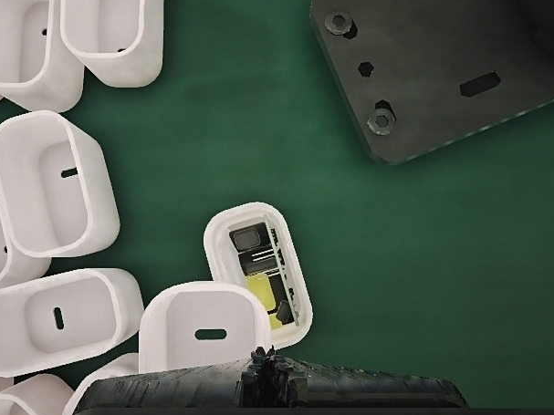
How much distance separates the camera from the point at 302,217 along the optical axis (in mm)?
267

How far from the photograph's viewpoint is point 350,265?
0.266 m

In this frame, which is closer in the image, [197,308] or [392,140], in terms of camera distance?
[197,308]

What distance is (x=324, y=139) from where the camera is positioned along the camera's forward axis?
10.60 inches

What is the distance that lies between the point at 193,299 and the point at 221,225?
5.9 cm

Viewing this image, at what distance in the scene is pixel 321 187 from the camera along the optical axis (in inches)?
10.55

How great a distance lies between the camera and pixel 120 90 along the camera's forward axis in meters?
0.270

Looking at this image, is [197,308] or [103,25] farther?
[103,25]

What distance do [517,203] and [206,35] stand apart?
0.451 feet

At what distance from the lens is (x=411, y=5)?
24.7 cm

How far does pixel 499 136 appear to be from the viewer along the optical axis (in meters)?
0.270

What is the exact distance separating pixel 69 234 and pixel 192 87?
74 millimetres

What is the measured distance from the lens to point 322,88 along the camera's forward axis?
27.1cm

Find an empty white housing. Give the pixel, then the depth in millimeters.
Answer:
[109, 6], 271 millimeters

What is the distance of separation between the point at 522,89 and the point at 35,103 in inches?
6.90

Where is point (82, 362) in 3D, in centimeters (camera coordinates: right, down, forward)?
(-7.4, 5.9, 26.3)

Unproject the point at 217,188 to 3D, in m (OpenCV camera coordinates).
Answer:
(-0.023, -0.007, 0.268)

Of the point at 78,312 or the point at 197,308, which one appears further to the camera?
the point at 78,312
